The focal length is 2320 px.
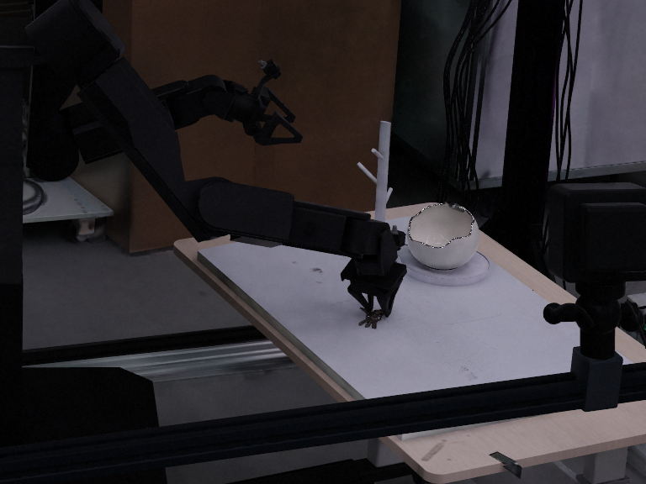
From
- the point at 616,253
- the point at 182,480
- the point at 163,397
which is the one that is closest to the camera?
the point at 616,253

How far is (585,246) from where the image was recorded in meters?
2.973

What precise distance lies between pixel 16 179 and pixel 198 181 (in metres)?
0.396

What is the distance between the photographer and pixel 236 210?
12.562ft

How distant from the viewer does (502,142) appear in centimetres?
601.9

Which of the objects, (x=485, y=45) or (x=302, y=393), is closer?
(x=302, y=393)

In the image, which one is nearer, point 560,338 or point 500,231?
point 560,338

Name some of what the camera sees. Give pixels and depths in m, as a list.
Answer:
- white bowl [434, 243]: 4.365 m

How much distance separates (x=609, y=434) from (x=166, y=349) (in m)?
1.623

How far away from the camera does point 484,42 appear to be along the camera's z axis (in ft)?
19.206

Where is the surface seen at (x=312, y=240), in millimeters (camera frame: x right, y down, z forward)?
(-18, -2, 3909)

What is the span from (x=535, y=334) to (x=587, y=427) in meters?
0.315

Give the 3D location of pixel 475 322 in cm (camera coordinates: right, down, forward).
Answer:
(27.1, 14.3, 412.4)

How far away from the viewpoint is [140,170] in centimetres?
385.7

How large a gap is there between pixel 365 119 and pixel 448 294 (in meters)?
1.784

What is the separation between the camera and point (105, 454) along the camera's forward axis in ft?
9.317

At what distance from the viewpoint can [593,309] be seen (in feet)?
9.964

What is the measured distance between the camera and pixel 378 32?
5876 mm
